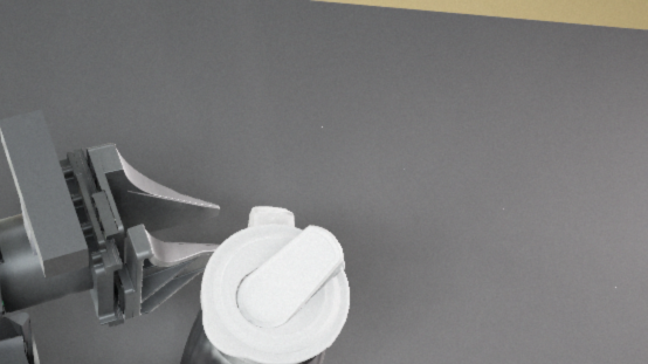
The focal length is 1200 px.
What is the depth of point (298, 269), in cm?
69.1
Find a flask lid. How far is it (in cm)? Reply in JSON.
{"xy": [295, 306], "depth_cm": 68.9}
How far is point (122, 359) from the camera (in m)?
0.912
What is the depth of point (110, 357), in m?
0.911
